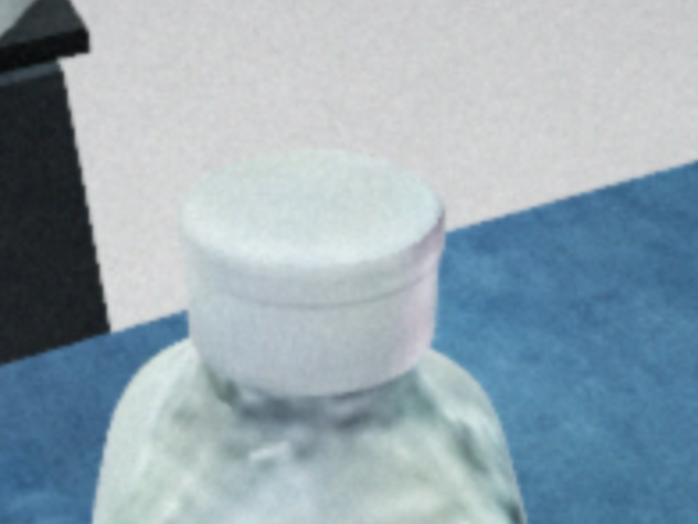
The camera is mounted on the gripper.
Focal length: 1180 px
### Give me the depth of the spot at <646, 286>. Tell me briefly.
Looks like 0.383 metres.

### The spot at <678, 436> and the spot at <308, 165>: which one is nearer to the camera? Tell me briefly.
Closer: the spot at <308, 165>

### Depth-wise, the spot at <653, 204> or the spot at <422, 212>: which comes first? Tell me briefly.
The spot at <422, 212> is nearer.

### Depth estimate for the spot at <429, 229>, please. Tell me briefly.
0.134 metres or so.

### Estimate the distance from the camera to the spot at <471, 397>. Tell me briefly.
I'd say 0.164 metres.

